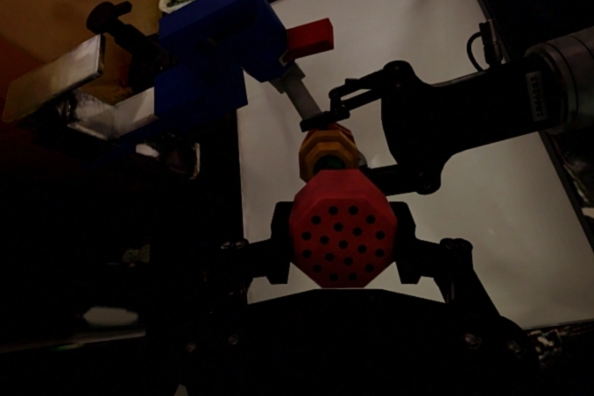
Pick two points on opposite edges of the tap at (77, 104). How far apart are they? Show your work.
True span ≈ 8.5 cm
Edges: (53, 59), (104, 153)
Span in the image = √((104 - 53)² + (153 - 59)²) = 107 px
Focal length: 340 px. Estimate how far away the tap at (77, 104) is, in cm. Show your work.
Distance from the camera = focal length · true span / span in the image = 340 · 8.5 / 107 = 27.0 cm
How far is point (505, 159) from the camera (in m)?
0.369
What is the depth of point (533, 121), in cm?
20.5
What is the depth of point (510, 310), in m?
0.292
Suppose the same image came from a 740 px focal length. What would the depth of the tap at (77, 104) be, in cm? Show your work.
Distance from the camera = focal length · true span / span in the image = 740 · 8.5 / 107 = 58.8 cm
